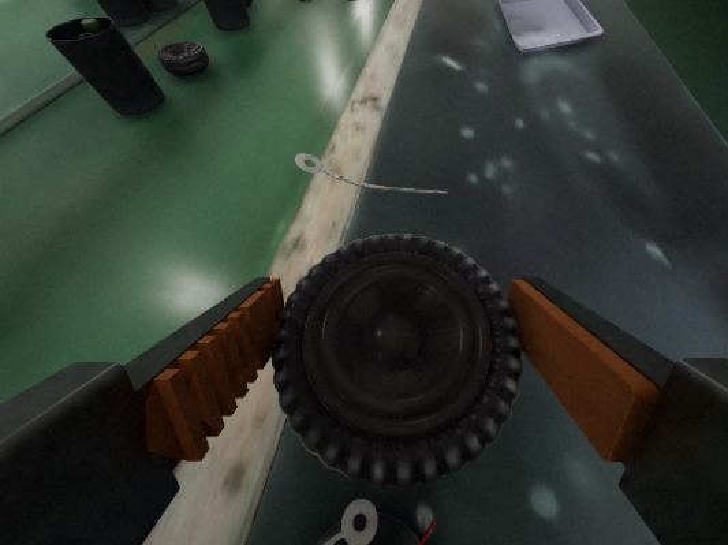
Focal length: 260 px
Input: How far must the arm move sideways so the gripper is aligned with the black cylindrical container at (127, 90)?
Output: left: 30.6 centimetres
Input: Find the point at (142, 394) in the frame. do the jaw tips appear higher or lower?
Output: higher
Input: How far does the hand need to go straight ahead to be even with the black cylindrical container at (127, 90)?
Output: about 28.9 centimetres
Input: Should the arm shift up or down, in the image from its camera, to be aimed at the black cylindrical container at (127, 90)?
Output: up
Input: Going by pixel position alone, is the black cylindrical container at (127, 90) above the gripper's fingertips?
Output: yes
